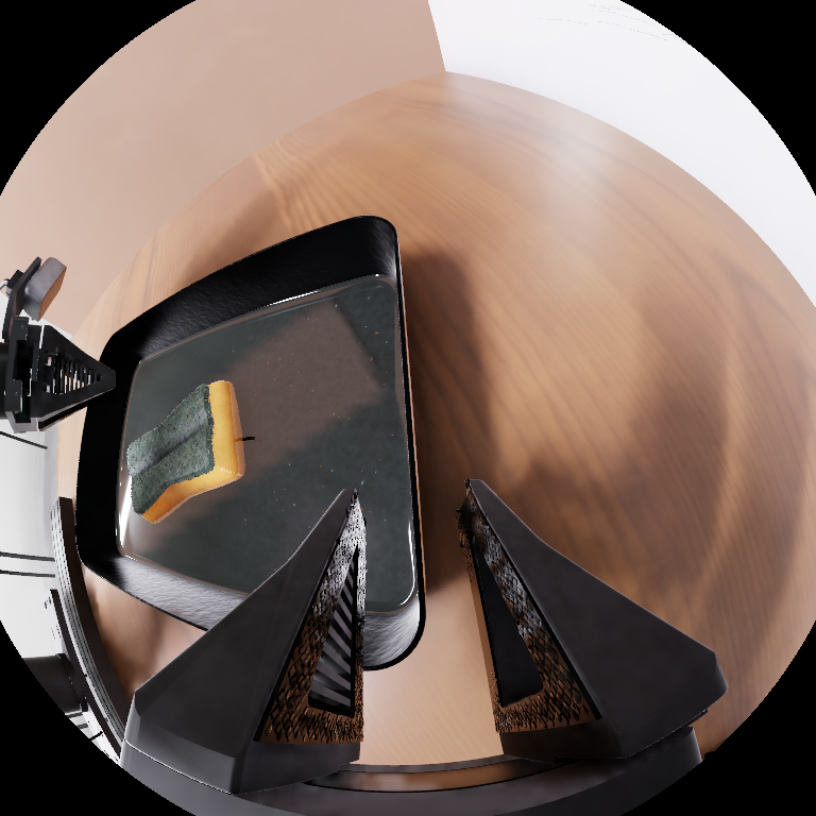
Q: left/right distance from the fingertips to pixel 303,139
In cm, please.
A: 12.3 cm left.
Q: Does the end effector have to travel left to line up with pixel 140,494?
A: Yes.
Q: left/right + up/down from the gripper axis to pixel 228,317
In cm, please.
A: 11.6 cm left; 2.7 cm up.
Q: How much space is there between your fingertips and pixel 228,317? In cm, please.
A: 17.6 cm.
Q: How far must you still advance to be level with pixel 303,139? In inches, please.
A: 14.6 in.
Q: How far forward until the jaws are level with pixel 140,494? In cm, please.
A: 3.7 cm.
